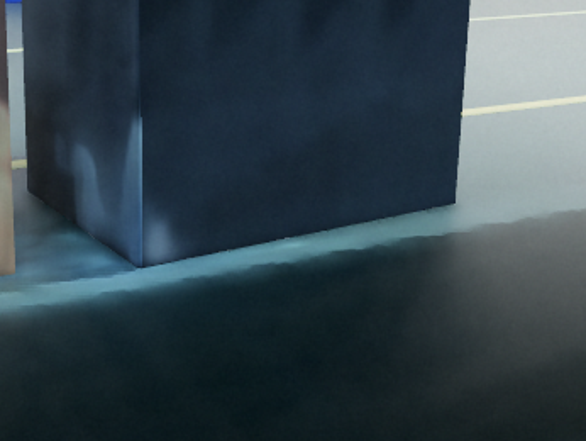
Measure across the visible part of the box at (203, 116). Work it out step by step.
Actual size ~ 64.3 cm
Opposite edges: (25, 116), (462, 118)
Size in the image = sqrt((462 - 25)**2 + (118 - 116)**2) = 437 px
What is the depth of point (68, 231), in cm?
135.3
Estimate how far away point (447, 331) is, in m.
1.043
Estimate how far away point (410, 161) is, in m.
1.403
